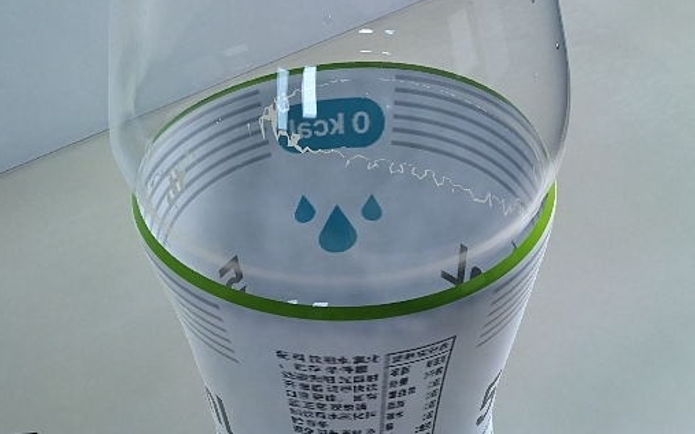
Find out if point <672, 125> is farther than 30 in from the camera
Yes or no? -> No
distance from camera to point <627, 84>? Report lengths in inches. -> 17.5
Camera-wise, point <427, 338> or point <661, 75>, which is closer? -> point <427, 338>
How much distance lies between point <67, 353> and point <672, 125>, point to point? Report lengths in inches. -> 12.1
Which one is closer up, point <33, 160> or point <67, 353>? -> point <67, 353>
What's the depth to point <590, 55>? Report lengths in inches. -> 18.6
